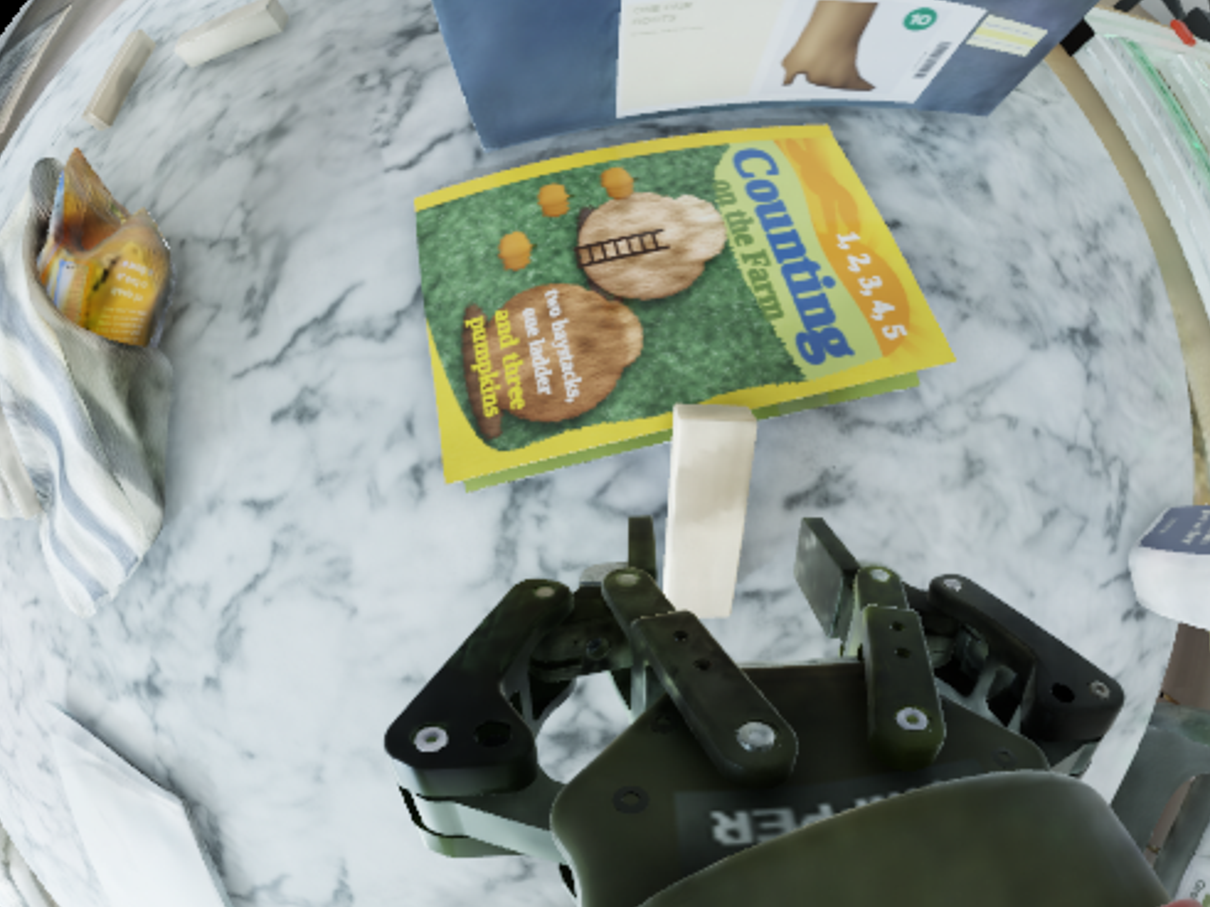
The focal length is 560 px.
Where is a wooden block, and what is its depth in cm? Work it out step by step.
Position in the image: (696, 521)
Edge pixels: (668, 508), (746, 513)
Size in pixels = √((746 − 668)² + (513 − 508)²) = 78 px
True size ≈ 2.6 cm
Distance from the camera = focal length × true size ÷ size in pixels = 560 × 2.6 ÷ 78 = 18.7 cm
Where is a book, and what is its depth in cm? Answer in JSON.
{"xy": [637, 287], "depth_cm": 19.5}
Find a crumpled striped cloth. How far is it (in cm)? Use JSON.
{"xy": [85, 390], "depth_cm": 13.5}
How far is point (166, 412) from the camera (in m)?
0.195
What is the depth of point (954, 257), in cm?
22.0
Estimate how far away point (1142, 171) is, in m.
0.260
